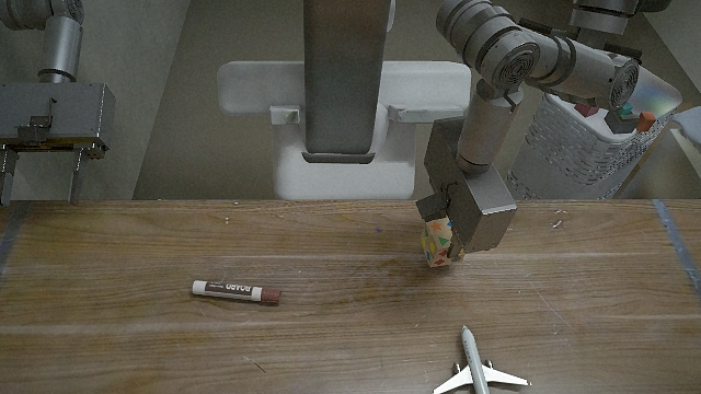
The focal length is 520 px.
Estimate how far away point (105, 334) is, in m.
0.69
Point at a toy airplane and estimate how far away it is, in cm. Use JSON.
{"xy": [472, 377], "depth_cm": 66.2}
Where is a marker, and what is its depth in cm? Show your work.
Location: (255, 294)
Edges: (193, 286), (260, 294)
Span in the image = sqrt((260 - 193)^2 + (294 - 286)^2) = 67 px
Physical span: about 9.5 cm
Depth = focal length * physical span / span in the image = 520 * 9.5 / 67 = 73.7 cm
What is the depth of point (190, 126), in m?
2.14
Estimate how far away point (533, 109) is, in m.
2.33
